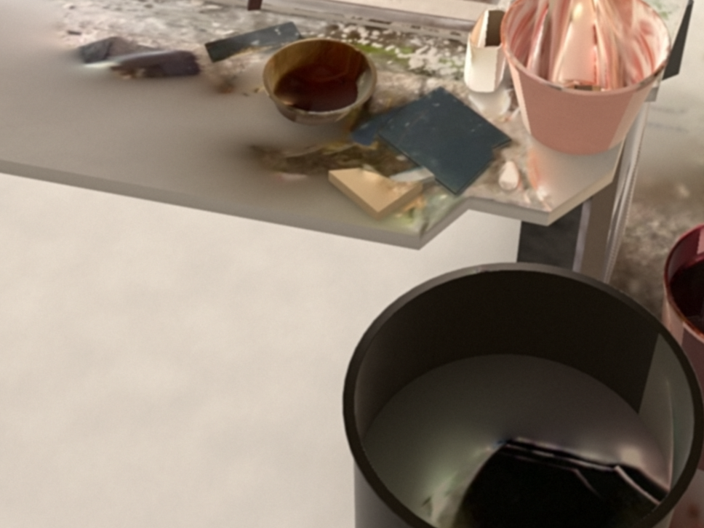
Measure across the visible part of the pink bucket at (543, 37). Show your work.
Actual size ≈ 24.2 cm
Edge pixels: (502, 20), (643, 102)
Size in the image = √((643 - 502)² + (102 - 20)²) = 163 px
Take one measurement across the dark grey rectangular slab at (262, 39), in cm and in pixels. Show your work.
Actual size ≈ 15.2 cm
Edge pixels: (208, 53), (298, 30)
Size in the image = √((298 - 208)² + (53 - 30)²) = 93 px
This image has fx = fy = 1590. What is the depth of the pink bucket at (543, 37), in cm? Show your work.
Distance = focal length × actual size / size in the image = 1590 × 24.2 / 163 = 236.1 cm
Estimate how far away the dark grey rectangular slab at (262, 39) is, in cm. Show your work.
Distance = focal length × actual size / size in the image = 1590 × 15.2 / 93 = 259.9 cm
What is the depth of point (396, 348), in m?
2.347
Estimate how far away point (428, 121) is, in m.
2.439
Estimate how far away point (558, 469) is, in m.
2.348
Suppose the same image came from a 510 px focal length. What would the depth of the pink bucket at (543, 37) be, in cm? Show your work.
Distance = focal length × actual size / size in the image = 510 × 24.2 / 163 = 75.7 cm
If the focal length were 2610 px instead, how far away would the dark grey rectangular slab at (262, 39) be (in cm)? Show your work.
Distance = focal length × actual size / size in the image = 2610 × 15.2 / 93 = 426.6 cm
